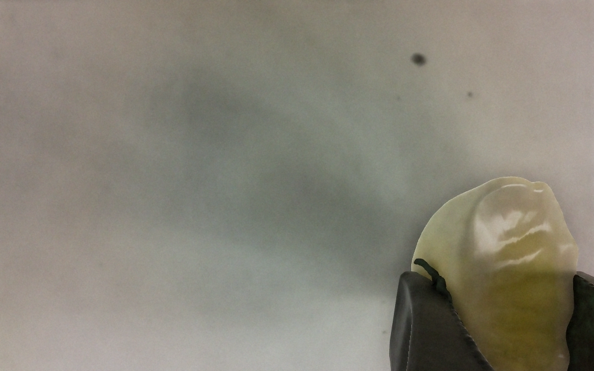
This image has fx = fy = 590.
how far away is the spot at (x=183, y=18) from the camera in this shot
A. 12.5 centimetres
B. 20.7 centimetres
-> A
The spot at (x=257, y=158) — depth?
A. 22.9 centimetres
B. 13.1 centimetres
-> B
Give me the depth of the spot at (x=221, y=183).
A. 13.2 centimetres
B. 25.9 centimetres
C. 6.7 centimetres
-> A
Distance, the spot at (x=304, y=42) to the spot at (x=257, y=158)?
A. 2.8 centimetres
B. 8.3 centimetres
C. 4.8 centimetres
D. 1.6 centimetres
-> A
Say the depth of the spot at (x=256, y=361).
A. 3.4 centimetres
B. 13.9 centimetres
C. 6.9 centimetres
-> B
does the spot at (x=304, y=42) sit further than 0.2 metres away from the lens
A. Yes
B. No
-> B
